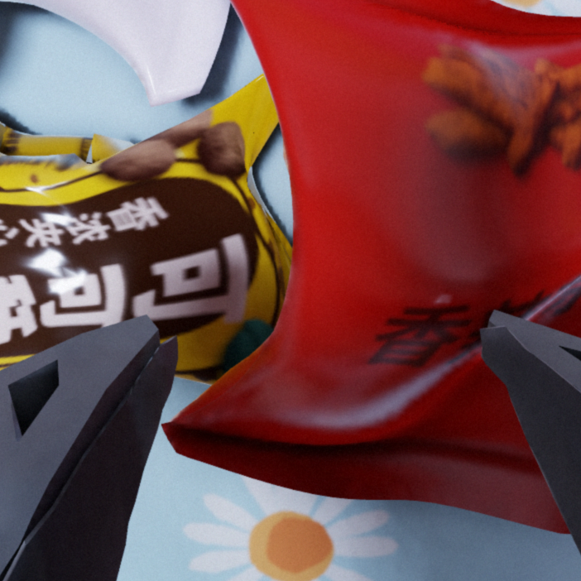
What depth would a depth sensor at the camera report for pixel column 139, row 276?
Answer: 13.7 centimeters
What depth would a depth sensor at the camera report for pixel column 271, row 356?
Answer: 11.0 centimeters
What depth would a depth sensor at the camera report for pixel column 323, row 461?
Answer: 14.4 centimeters
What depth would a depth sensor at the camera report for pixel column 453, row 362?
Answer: 9.6 centimeters
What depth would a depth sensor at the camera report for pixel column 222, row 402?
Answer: 12.5 centimeters
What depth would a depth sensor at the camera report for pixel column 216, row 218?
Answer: 14.9 centimeters
